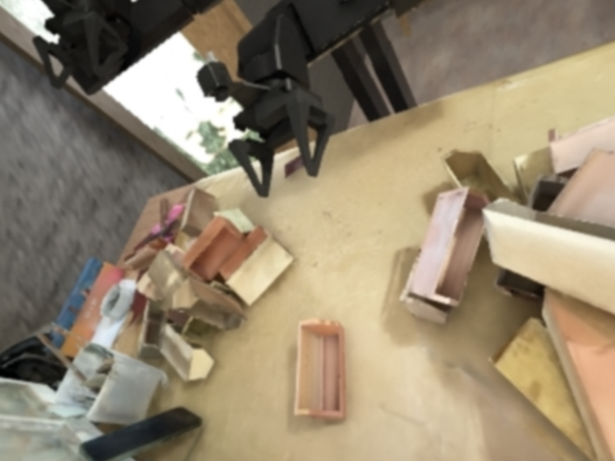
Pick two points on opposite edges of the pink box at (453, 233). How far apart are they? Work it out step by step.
Real size ≈ 12.2 cm
Endpoints: (432, 299), (469, 186)
Apparent size = √((469 − 432)² + (299 − 186)²) = 119 px
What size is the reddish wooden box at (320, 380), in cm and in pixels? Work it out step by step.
Real size ≈ 12.7 cm
Endpoints: (320, 320), (320, 420)
Apparent size = 420 − 320 = 100 px
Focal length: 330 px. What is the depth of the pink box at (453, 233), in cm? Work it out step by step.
Depth = focal length × real size / apparent size = 330 × 12.2 / 119 = 33.8 cm
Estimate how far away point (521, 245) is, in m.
0.269
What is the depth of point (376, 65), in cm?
94.0
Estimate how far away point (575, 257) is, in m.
0.227
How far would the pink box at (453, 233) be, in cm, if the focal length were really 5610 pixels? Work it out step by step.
Depth = focal length × real size / apparent size = 5610 × 12.2 / 119 = 575.1 cm
